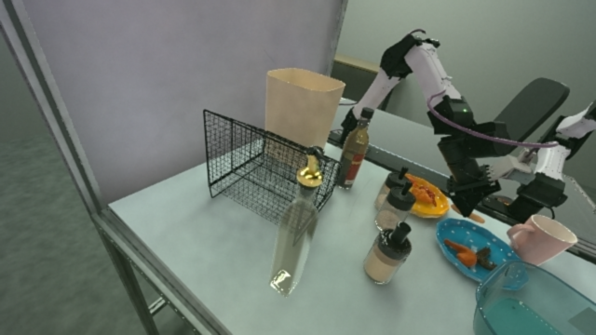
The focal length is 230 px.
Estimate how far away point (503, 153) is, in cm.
45.5
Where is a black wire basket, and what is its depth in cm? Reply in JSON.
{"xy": [206, 144], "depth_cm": 49.4}
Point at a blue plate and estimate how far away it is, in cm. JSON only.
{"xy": [466, 228], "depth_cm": 63.7}
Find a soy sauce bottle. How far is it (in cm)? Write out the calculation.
Position in the image: (355, 139)
Endpoints: (342, 149), (363, 157)
Span in pixels = sqrt((363 - 342)^2 + (157 - 149)^2) = 22 px
Real span: about 6.2 cm
Distance = focal length * real span / span in pixels = 230 * 6.2 / 22 = 64.8 cm
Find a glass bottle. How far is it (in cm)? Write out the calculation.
Position in the image: (288, 247)
Endpoints: (276, 235), (309, 246)
Span in pixels = sqrt((309 - 276)^2 + (246 - 235)^2) = 35 px
Real span: about 5.5 cm
Distance = focal length * real span / span in pixels = 230 * 5.5 / 35 = 36.1 cm
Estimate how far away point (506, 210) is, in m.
0.744
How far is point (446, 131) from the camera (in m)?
0.522
